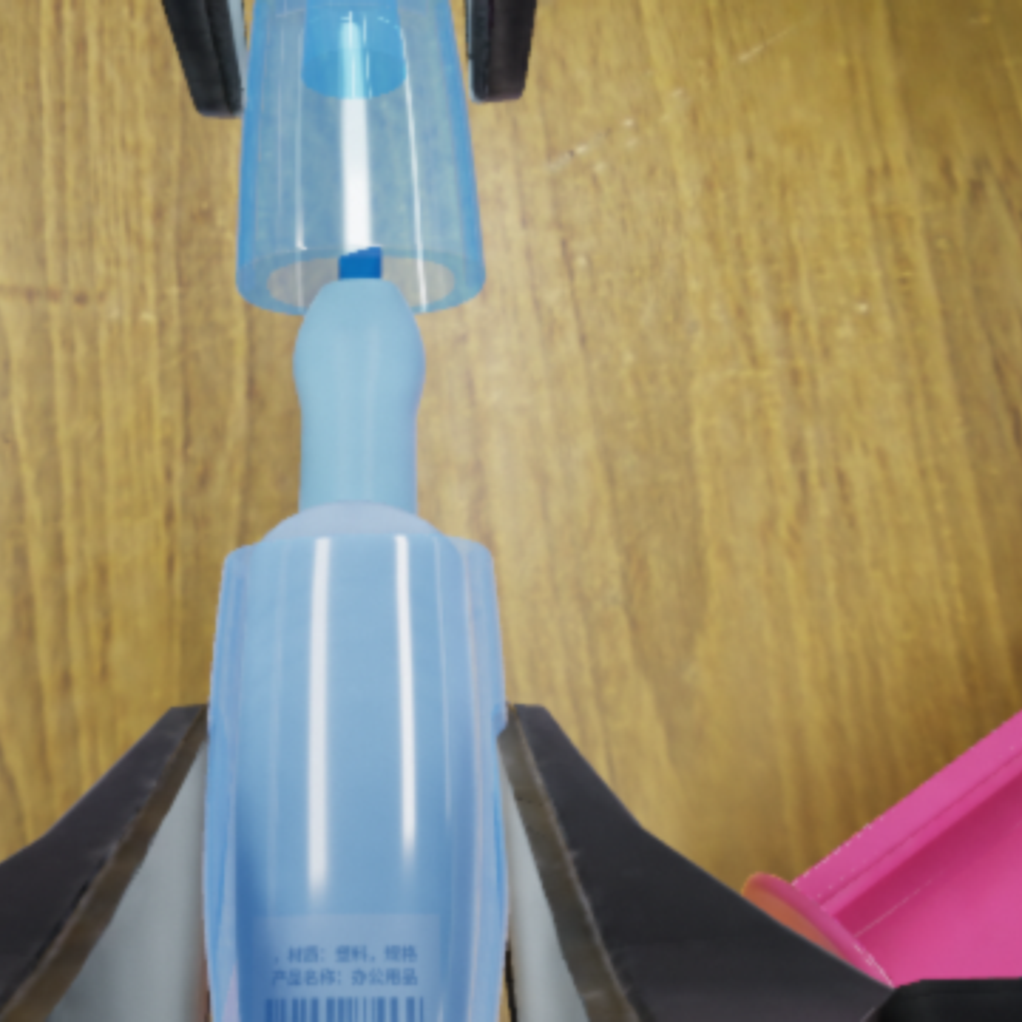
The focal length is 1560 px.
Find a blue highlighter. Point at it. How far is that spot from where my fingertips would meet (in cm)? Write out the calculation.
Where the fingertips would meet: at (357, 680), depth ≈ 14.5 cm
Blue highlighter: at (361, 643), depth ≈ 13.5 cm
Forward = object depth − fingertip depth = 13.5 − 14.5 = -1.0 cm
Right of the fingertips ≈ 0.1 cm
Down from the fingertips ≈ -0.4 cm
Straight-line distance = √(forward² + right² + down²) = √((-1.0)² + 0.1² + (-0.4)²) = 1.1 cm
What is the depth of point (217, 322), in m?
0.326
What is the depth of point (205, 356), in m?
0.323
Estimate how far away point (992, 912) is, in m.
0.267
